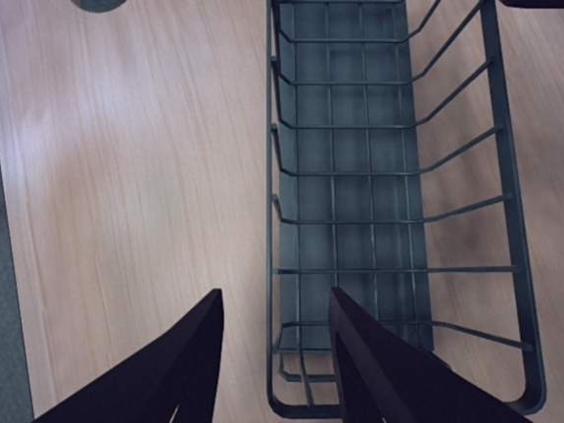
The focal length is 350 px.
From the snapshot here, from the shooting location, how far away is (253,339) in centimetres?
21.2

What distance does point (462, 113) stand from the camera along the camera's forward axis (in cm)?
24.0

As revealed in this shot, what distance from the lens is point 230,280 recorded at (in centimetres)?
21.8

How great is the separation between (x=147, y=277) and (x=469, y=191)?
0.709 feet

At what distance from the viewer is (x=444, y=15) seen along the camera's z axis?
0.831 ft

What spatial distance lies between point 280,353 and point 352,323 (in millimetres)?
124

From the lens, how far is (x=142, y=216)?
0.224 m

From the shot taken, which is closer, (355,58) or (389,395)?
(389,395)

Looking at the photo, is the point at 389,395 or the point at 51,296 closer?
the point at 389,395

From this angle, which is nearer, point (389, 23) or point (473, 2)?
point (389, 23)

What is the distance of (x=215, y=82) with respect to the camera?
0.241 m

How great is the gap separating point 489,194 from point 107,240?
0.251 m

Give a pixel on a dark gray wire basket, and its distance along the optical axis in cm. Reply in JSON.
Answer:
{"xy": [329, 240], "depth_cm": 20.5}

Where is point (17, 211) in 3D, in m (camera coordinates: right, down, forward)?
(-0.171, 0.000, 0.224)

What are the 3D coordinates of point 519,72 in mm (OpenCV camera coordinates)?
(169, -98, 246)

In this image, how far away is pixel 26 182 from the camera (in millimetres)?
227

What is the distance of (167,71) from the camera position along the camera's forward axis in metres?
0.242

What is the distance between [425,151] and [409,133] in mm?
33
